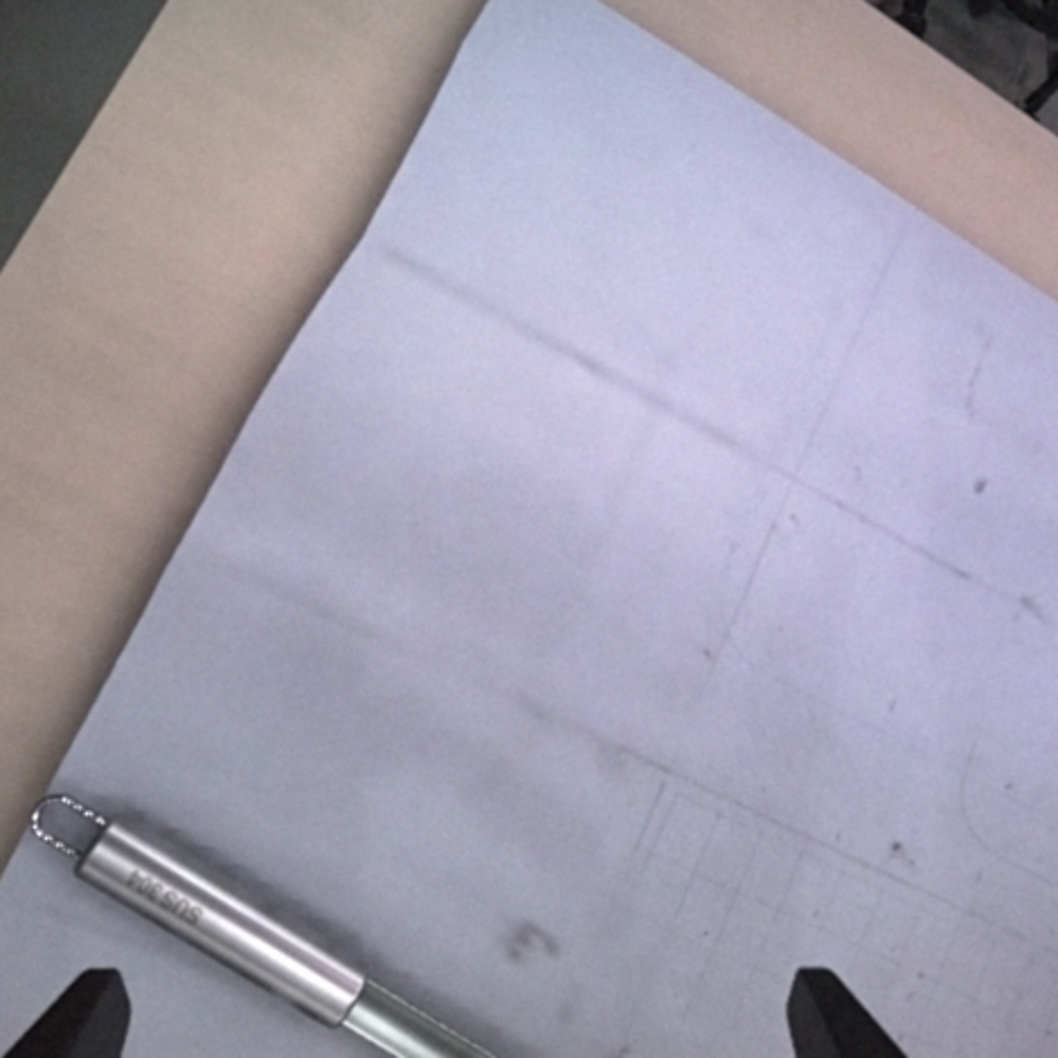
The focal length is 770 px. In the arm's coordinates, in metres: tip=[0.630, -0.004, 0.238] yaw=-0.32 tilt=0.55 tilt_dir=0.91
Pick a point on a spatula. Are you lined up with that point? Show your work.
Spatula: pixel (352, 1002)
Going straight down, the gripper lands at: (373, 717)
Gap right in the image ≈ -0.007 m
Gap up in the image ≈ -0.088 m
Image right, in the arm's axes = (cos(yaw), sin(yaw)) = (cos(-0.32), sin(-0.32)) = (0.949, -0.315)
Image up, in the arm's axes = (-sin(yaw), cos(yaw)) = (0.315, 0.949)
Move = gap right · image right + gap up · image up = -0.007 · (0.949, -0.315) + (-0.088) · (0.315, 0.949) = (-0.034, -0.081) m
Target = tip + move = (0.630, -0.004) + (-0.034, -0.081) = (0.596, -0.085) m
Length of the move = √((-0.034)² + (-0.081)²) = 0.088 m
Lined up (within 0.02 m)? 0.088 ≥ 0.02, so no
